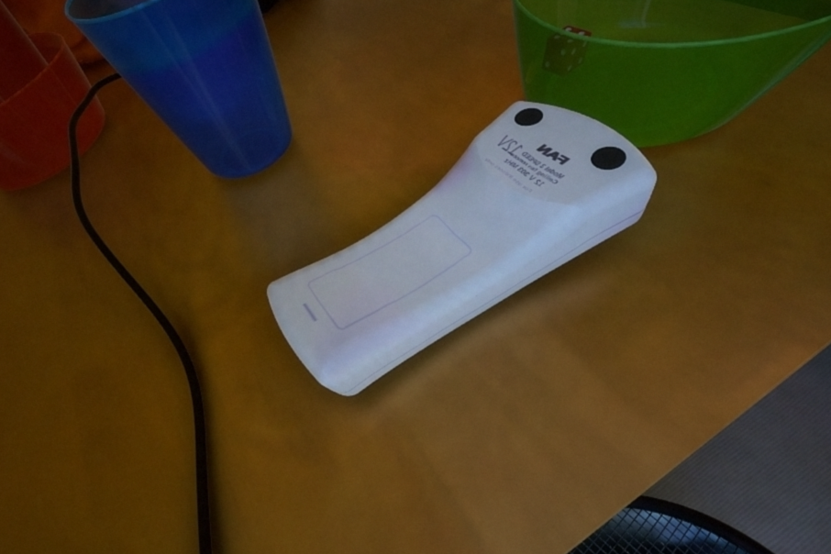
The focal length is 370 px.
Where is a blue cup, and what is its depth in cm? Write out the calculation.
Pixel: (182, 76)
Opposite edges: (145, 102), (257, 0)
Span in pixels = sqrt((257 - 145)**2 + (102 - 0)**2) = 151 px
True span ~ 6.6 cm
Depth = focal length * true span / span in pixels = 370 * 6.6 / 151 = 16.2 cm
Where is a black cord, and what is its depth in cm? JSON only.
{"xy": [199, 414], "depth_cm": 13.9}
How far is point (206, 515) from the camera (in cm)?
12.1
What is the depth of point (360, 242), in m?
0.13
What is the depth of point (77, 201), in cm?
18.0
